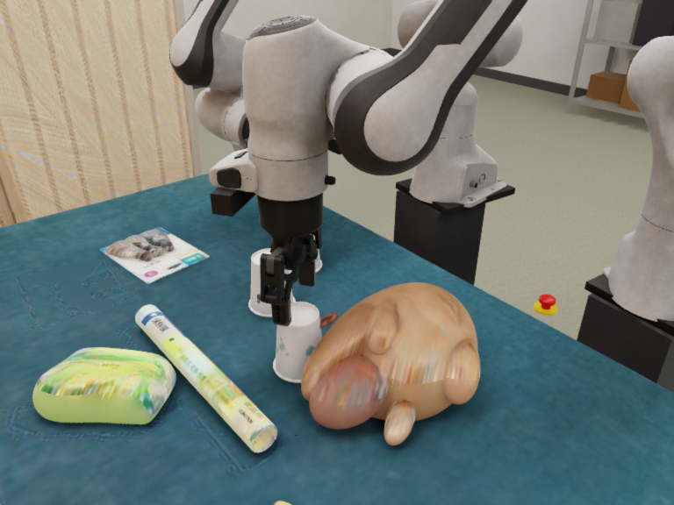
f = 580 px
[request] Distance from camera: which is greater, the spot at (230, 479) or the spot at (197, 103)?
[reply] spot at (197, 103)
[request] camera to the tan plush toy seen at (381, 342) distance pls
[cm] A rough figure will do.
[reply] 68
[request] Out of the spot at (132, 459) and the spot at (518, 368), which one is the farther away?
[reply] spot at (518, 368)
